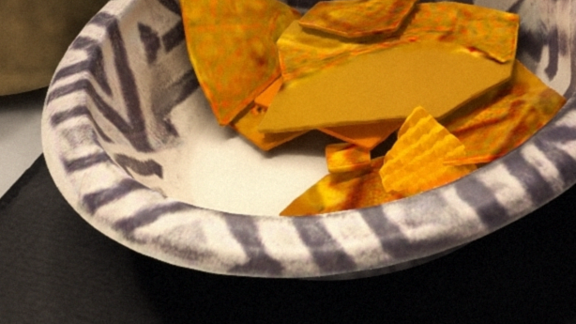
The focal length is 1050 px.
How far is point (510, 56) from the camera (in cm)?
27.5
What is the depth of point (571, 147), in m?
0.215
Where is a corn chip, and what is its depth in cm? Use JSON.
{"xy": [435, 141], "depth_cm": 25.9}
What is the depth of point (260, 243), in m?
0.211
